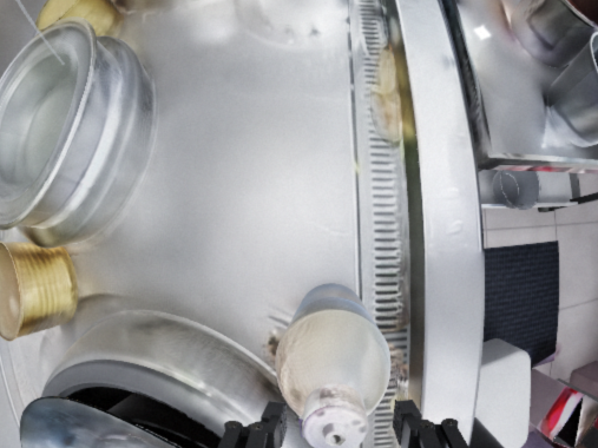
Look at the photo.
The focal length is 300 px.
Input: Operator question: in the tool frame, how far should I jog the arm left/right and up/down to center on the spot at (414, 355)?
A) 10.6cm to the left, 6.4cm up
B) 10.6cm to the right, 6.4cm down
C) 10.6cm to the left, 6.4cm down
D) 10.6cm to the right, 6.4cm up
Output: B
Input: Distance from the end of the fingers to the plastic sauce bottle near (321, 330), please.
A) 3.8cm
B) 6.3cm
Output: B
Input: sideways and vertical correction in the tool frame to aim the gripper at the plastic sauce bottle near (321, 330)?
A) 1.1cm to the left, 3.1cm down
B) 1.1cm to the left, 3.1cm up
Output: B
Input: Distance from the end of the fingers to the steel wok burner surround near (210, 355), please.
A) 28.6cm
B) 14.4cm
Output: A
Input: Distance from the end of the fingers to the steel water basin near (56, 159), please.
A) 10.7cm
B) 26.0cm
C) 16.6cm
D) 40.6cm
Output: D
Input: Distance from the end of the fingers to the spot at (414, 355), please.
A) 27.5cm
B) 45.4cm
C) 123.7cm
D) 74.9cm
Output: A
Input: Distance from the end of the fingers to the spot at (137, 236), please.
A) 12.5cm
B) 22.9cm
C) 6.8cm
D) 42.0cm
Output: D
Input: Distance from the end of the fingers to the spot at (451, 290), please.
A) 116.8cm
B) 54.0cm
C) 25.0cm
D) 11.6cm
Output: C
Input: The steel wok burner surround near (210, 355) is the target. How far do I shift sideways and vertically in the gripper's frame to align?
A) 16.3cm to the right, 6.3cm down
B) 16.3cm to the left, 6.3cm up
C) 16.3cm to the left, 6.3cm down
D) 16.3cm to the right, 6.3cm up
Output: C
